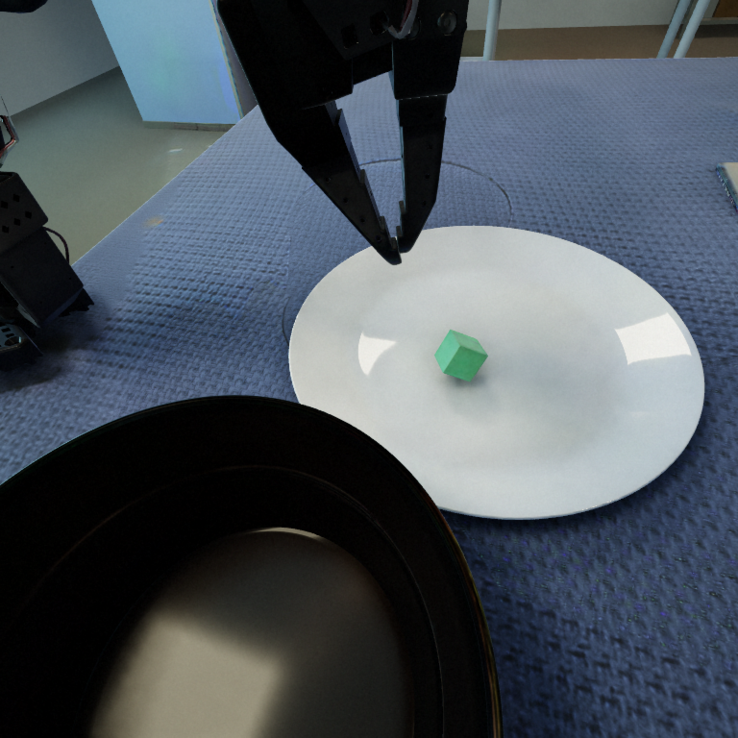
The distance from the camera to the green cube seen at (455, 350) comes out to 24.1 centimetres.
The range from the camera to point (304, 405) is 15.2 centimetres.
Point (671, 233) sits 35.3 centimetres from the camera.
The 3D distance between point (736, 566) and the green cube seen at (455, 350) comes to 15.9 centimetres.
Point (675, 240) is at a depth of 34.6 centimetres.
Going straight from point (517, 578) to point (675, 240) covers 31.5 centimetres.
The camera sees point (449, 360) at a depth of 24.3 centimetres.
